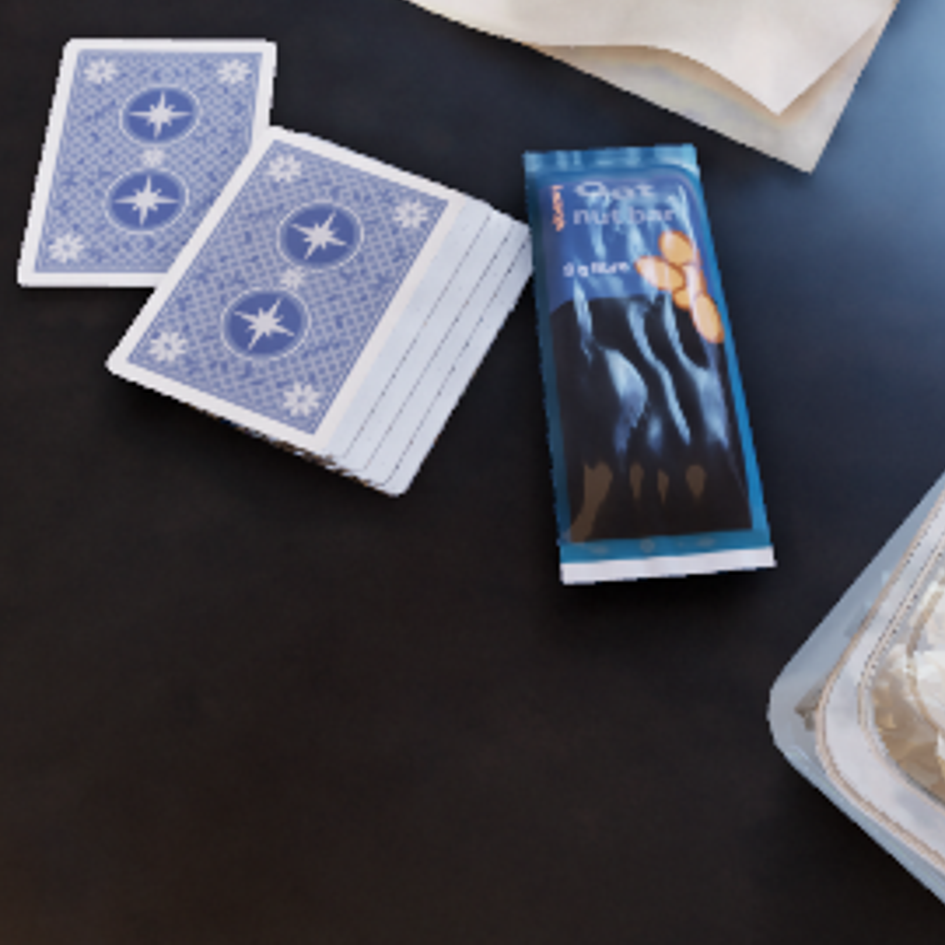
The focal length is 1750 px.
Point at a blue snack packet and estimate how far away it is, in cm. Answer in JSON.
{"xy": [649, 285], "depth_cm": 46.1}
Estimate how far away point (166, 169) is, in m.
0.50
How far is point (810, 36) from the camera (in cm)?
51.7
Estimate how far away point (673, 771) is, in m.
0.40
